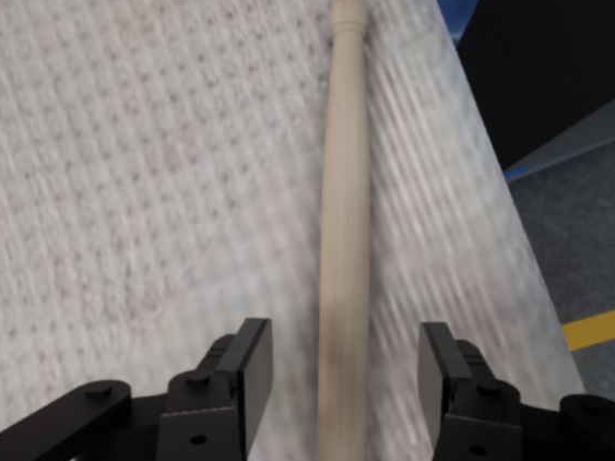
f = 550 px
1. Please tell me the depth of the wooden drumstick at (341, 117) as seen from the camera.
About 18.8 centimeters.
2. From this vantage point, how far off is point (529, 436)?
About 10.2 centimeters.
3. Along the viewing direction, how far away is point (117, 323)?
About 20.4 centimeters.
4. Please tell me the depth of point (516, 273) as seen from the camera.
About 19.5 centimeters.
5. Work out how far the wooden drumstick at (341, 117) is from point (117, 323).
About 11.0 centimeters.
